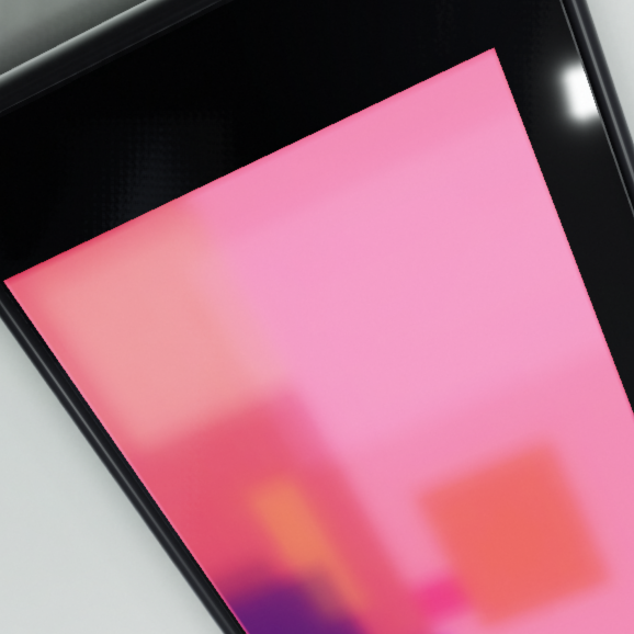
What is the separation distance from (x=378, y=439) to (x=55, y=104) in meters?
0.061

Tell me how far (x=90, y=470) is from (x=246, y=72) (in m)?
0.067

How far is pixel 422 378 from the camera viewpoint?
0.434 ft

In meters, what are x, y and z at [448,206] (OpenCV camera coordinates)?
(0.016, -0.014, 0.122)

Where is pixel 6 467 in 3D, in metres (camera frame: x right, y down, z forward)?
(-0.047, 0.023, 0.148)

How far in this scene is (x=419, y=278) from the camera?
0.412 ft

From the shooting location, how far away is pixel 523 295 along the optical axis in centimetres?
12.7

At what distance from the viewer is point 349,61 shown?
114mm

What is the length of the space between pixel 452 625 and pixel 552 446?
35 mm

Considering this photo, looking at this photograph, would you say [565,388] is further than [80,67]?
Yes

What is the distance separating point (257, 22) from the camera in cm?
11.1

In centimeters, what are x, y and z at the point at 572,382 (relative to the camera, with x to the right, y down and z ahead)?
(3.5, 0.9, 13.3)

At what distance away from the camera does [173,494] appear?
0.139 m

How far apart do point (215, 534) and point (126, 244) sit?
0.152 ft

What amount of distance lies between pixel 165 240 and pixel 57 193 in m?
0.014

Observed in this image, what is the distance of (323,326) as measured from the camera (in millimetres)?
128

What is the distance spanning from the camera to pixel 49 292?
124 millimetres

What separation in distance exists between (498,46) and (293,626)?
91mm

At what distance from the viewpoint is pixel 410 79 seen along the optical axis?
4.52 inches
